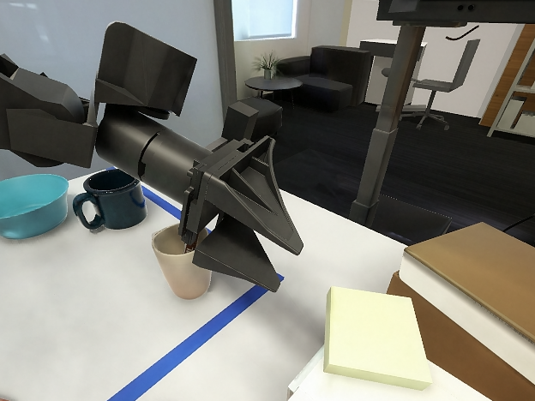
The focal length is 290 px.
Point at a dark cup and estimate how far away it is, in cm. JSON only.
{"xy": [116, 205], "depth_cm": 55.1}
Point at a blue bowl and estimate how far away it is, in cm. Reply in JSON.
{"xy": [9, 200], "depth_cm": 61.3}
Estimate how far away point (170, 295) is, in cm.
45.6
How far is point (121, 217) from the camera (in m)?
0.57
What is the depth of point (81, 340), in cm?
39.0
